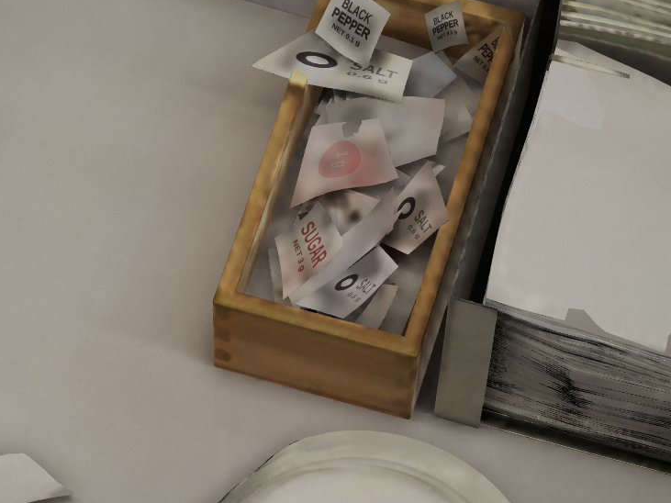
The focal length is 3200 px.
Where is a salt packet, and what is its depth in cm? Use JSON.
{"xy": [431, 215], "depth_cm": 135.9}
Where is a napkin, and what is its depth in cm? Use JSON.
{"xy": [574, 206], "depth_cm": 130.8}
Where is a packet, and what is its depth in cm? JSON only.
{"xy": [331, 172], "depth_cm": 137.3}
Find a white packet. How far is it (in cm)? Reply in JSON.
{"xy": [419, 139], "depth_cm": 137.8}
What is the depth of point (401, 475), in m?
1.332
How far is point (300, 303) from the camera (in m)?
1.344
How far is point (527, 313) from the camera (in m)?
1.292
